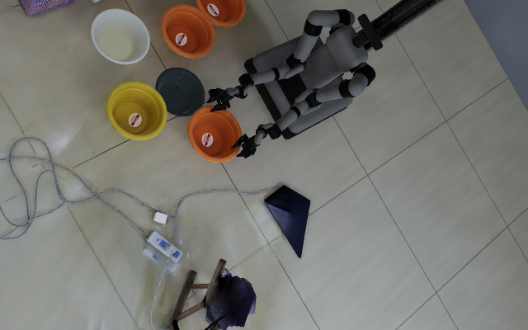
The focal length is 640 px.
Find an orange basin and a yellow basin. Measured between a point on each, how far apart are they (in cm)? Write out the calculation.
Orange basin: at (197, 42), depth ≈ 343.7 cm
Yellow basin: at (139, 104), depth ≈ 318.7 cm
Difference in the image plane ≈ 44.7 cm
Depth difference = 343.7 - 318.7 = 25.0 cm
Distance = √(difference in the image plane² + depth difference²) = √(44.7² + 25.0²) = 51.2 cm
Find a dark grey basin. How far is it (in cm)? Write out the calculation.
Position in the image: (180, 101)
Edge pixels: (169, 68), (192, 113)
Size in the image = √((192 - 169)² + (113 - 68)²) = 51 px
True size ≈ 25.8 cm
Distance from the camera = focal length × true size / size in the image = 640 × 25.8 / 51 = 323.8 cm
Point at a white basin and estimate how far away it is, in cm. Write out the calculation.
Position in the image: (122, 30)
Edge pixels: (98, 14), (142, 58)
Size in the image = √((142 - 98)² + (58 - 14)²) = 62 px
True size ≈ 29.2 cm
Distance from the camera = focal length × true size / size in the image = 640 × 29.2 / 62 = 301.4 cm
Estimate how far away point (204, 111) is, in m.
3.23
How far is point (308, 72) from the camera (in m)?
3.36
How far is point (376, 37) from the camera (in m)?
2.94
